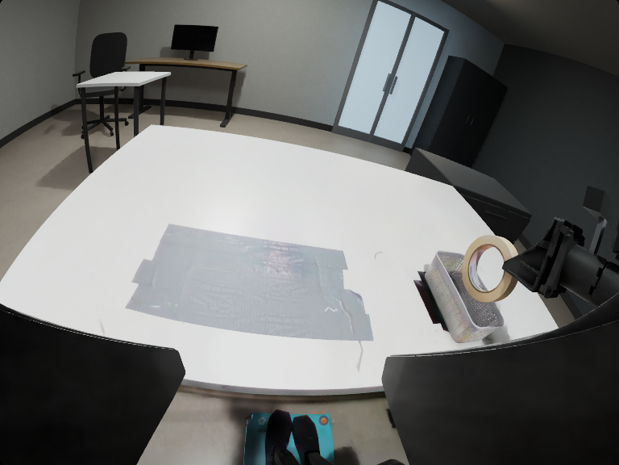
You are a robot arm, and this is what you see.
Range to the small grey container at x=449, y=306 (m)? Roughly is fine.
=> Approx. 0.40m.
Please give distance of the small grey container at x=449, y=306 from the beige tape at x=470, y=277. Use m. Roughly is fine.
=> Approx. 0.06m.
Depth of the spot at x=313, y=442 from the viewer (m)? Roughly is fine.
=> Approx. 0.72m.
